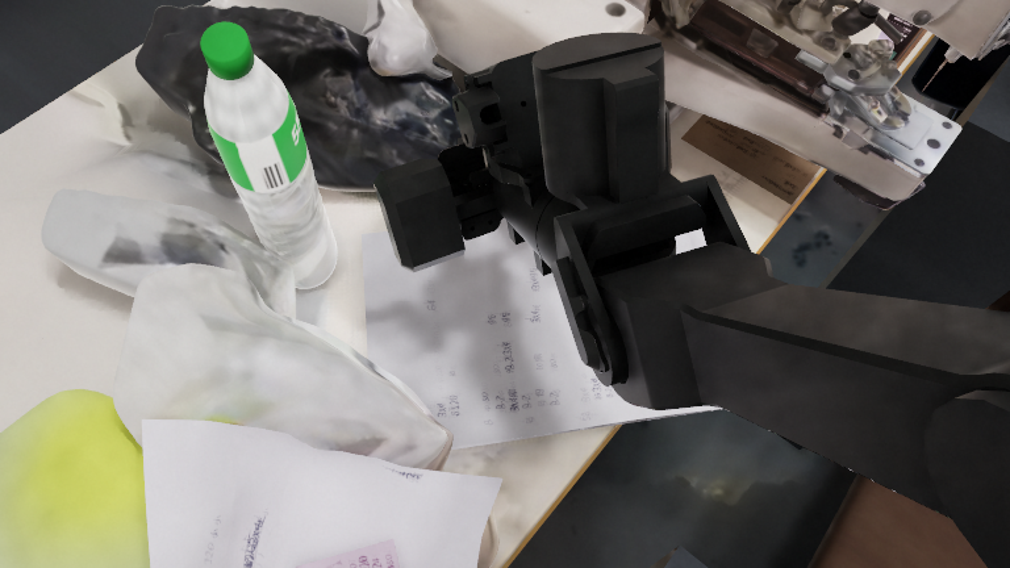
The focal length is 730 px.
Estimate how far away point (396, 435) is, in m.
0.436
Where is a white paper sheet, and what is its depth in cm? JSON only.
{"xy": [257, 483], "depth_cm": 41.2}
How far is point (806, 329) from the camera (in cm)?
19.6
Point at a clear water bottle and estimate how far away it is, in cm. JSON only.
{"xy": [274, 151], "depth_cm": 42.3}
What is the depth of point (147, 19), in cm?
176.6
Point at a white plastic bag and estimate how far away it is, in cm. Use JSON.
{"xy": [170, 364], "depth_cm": 40.9}
